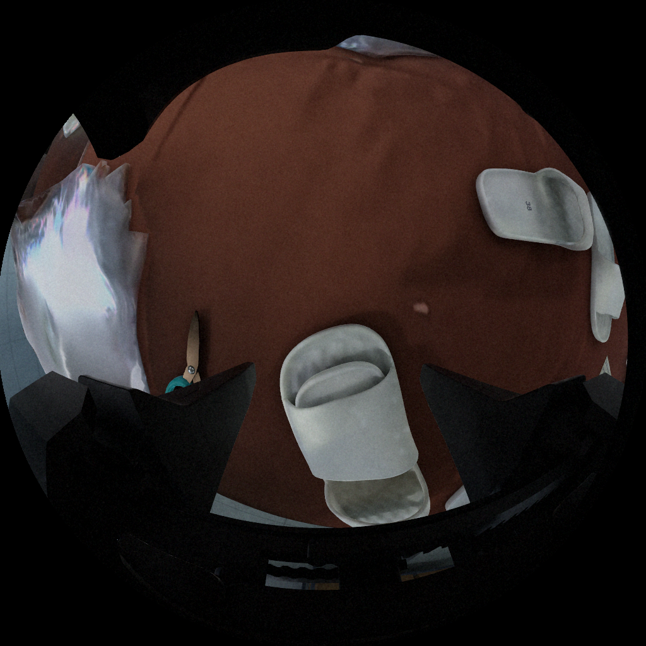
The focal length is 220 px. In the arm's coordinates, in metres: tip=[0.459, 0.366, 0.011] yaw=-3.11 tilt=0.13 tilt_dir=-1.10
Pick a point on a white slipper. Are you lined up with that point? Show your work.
White slipper: pixel (535, 209)
Spot straight below the gripper: (338, 343)
Offset right in the picture ≈ 0.215 m
Offset up in the picture ≈ 0.145 m
Picture right, in the arm's axes = (cos(yaw), sin(yaw)) = (cos(-3.11), sin(-3.11)) = (-1.000, -0.032)
Picture up, in the arm's axes = (-sin(yaw), cos(yaw)) = (0.032, -1.000)
Move = offset right × picture right + offset up × picture up = 0.215 × (-1.000, -0.032) + 0.145 × (0.032, -1.000) = (-0.210, -0.152) m
New position = tip + move = (0.459, 0.366) + (-0.210, -0.152) = (0.249, 0.214) m
Length of the move = √((-0.210)² + (-0.152)²) = 0.259 m
Lined up (within 0.02 m)? 0.259 ≥ 0.02, so no
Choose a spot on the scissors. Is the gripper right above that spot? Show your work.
Scissors: pixel (193, 374)
Spot straight below the gripper: (338, 343)
Offset right in the picture ≈ -0.137 m
Offset up in the picture ≈ -0.038 m
Picture right, in the arm's axes = (cos(yaw), sin(yaw)) = (cos(-3.11), sin(-3.11)) = (-1.000, -0.032)
Picture up, in the arm's axes = (-sin(yaw), cos(yaw)) = (0.032, -1.000)
Move = offset right × picture right + offset up × picture up = -0.137 × (-1.000, -0.032) + (-0.038) × (0.032, -1.000) = (0.136, 0.042) m
New position = tip + move = (0.459, 0.366) + (0.136, 0.042) = (0.595, 0.408) m
Length of the move = √(0.136² + 0.042²) = 0.142 m
Lined up (within 0.02 m)? 0.142 ≥ 0.02, so no
